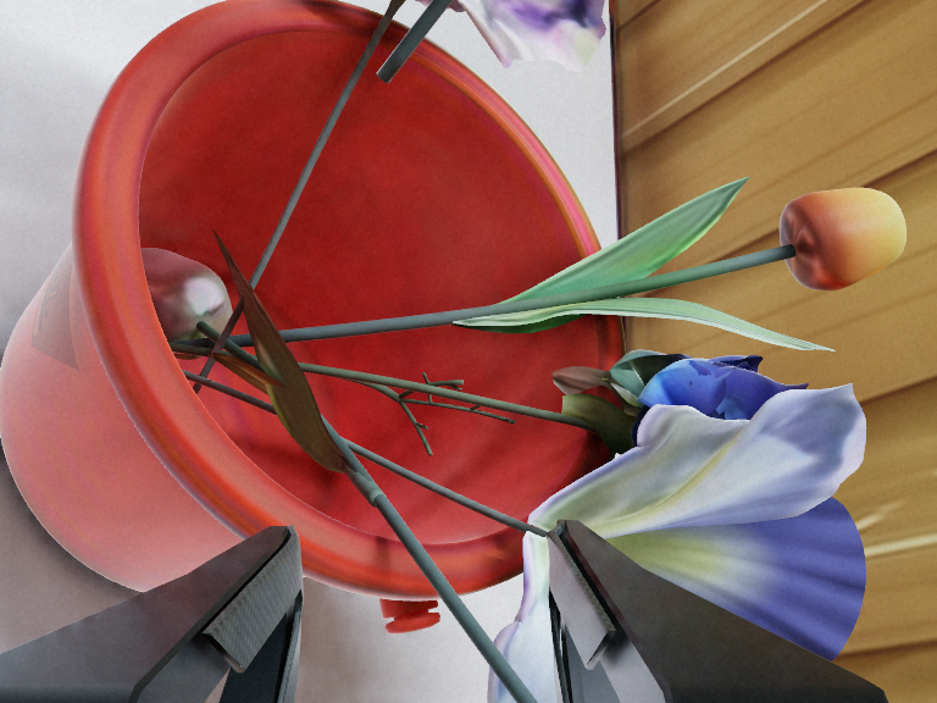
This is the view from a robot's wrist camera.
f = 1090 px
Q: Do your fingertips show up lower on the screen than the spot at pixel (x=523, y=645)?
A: No.
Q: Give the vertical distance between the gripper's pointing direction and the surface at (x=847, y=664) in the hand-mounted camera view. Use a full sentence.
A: Relative to where the jaws point in the wrist view, the surface at (x=847, y=664) is 21.9 centimetres down.
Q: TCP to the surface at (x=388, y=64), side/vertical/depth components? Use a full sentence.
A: Relative to the gripper's fingertips, the surface at (x=388, y=64) is positioned 1.3 centimetres left, 6.4 centimetres up and 11.4 centimetres forward.
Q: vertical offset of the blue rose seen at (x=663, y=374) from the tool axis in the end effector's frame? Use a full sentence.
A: The up/down offset of the blue rose seen at (x=663, y=374) from the tool axis, in the gripper's frame, is 3.7 centimetres down.
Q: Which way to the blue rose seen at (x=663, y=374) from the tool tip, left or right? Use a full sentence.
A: To center on the blue rose seen at (x=663, y=374), the arm must translate right.
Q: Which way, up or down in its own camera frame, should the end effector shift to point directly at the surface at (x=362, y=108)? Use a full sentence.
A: In my own camera frame, to point at the surface at (x=362, y=108) I have to go up.
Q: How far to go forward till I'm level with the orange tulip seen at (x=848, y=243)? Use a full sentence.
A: The forward offset of the orange tulip seen at (x=848, y=243) from the gripper's fingertips along the gripper's pointing direction is 20.7 centimetres.
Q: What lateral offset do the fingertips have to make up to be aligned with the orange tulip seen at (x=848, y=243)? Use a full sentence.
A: To be in line with the orange tulip seen at (x=848, y=243), the fingertips should slide 13.6 centimetres right.
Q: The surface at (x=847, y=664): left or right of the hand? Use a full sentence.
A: Measured against the claw, the surface at (x=847, y=664) lies right.
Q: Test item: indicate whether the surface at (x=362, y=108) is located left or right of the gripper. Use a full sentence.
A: To line up with the surface at (x=362, y=108), the gripper must shift left.
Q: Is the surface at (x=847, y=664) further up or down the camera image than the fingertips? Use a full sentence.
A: The surface at (x=847, y=664) is further down in the camera image.
